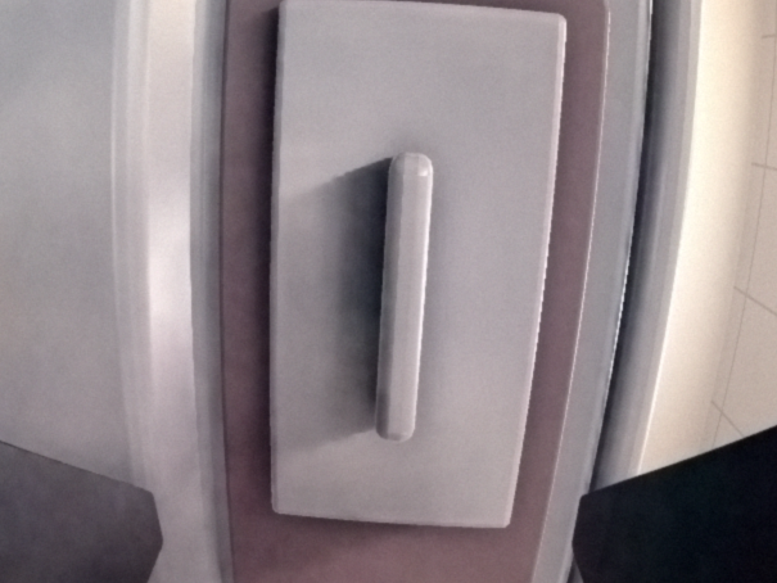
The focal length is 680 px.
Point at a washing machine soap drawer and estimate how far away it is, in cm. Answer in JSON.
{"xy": [412, 346], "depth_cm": 10.9}
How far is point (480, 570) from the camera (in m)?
0.137
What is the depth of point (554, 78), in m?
0.109
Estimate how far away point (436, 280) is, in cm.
11.8
